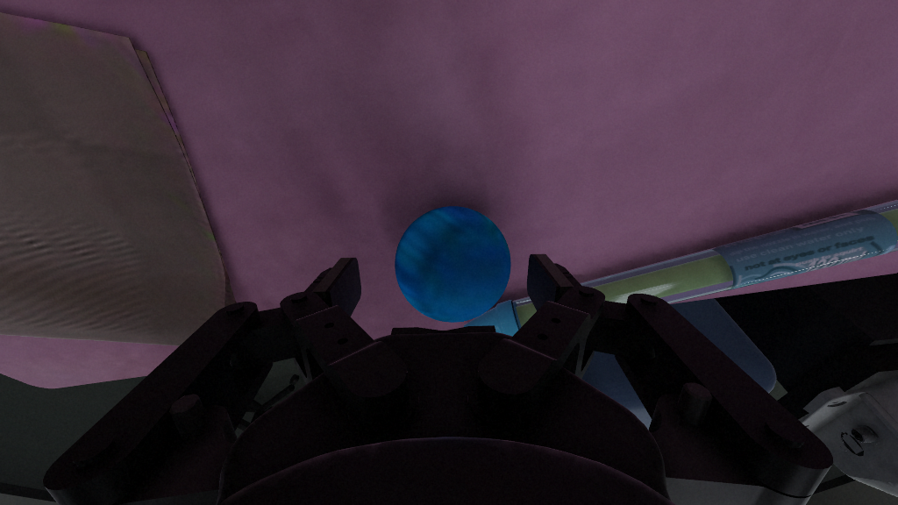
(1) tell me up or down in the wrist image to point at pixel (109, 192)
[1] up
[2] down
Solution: [1] up
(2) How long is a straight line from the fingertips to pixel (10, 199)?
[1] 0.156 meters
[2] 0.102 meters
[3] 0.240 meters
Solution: [3] 0.240 meters
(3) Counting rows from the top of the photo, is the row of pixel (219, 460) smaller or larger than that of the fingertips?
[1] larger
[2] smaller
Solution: [1] larger
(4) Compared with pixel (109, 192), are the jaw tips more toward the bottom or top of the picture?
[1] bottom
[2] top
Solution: [1] bottom
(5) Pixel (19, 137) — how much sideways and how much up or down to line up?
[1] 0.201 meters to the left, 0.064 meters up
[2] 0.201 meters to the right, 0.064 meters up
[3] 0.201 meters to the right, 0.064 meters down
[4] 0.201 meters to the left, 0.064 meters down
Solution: [1] 0.201 meters to the left, 0.064 meters up
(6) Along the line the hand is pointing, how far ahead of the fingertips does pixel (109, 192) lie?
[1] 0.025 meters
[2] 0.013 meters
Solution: [1] 0.025 meters
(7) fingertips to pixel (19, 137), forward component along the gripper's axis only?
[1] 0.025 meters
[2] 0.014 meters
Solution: [2] 0.014 meters
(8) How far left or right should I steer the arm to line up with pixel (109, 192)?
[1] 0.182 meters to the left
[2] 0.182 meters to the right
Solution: [1] 0.182 meters to the left
